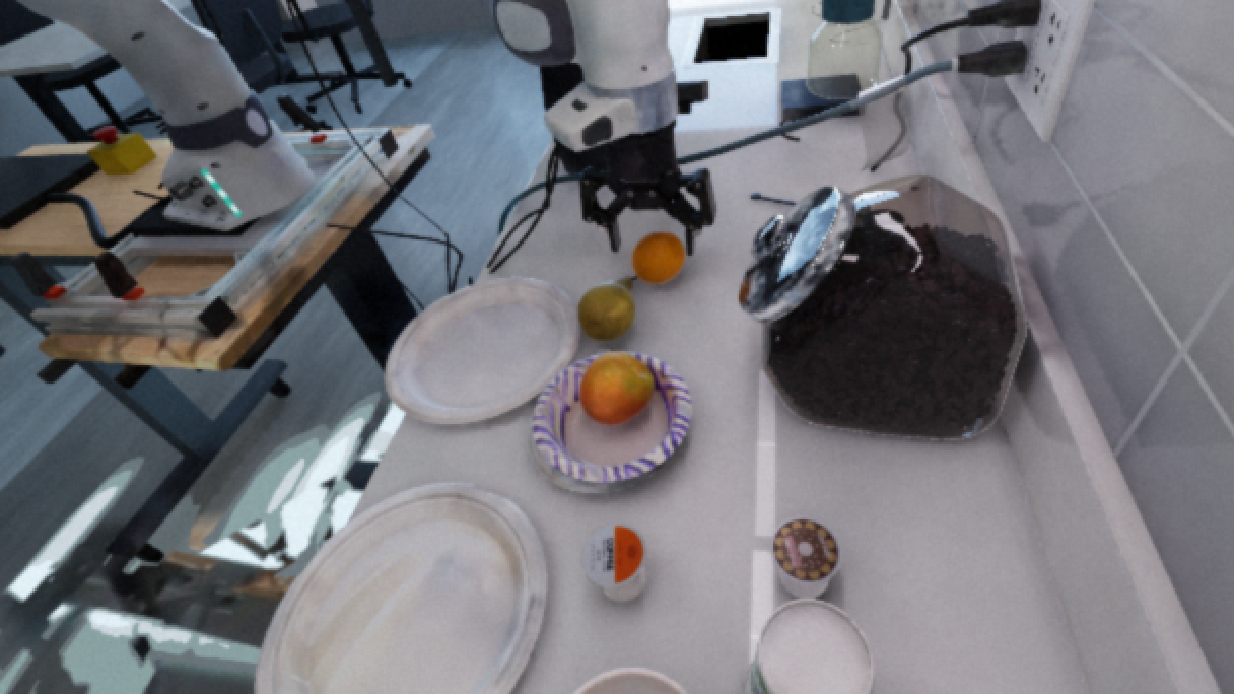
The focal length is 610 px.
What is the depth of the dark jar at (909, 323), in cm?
50.2
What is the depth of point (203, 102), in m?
0.782
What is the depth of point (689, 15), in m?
1.446
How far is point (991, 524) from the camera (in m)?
0.474
